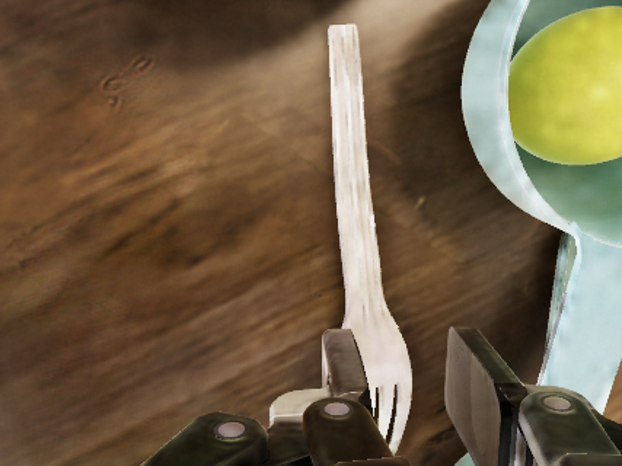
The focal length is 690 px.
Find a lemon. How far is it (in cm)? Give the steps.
Location: (580, 104)
Edges: (600, 7), (600, 163)
Size in pixels = 163 - 7 = 156 px
Real size ≈ 4.6 cm
Distance = focal length · real size / size in pixels = 690 · 4.6 / 156 = 20.3 cm
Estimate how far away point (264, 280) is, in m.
0.231
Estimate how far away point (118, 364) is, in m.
0.226
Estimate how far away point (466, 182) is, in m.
0.241
